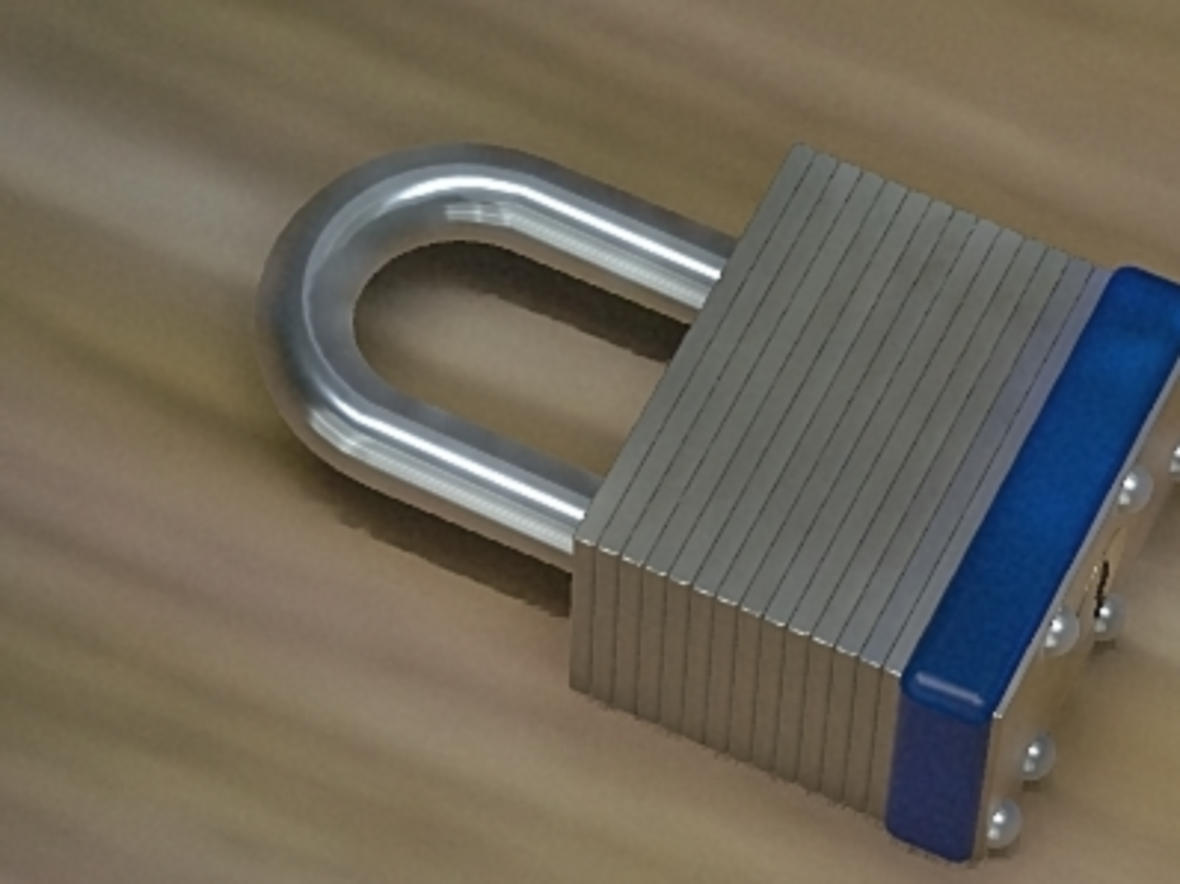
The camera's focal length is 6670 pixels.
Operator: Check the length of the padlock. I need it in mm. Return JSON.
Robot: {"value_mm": 74}
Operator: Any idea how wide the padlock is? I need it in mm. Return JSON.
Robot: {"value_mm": 48}
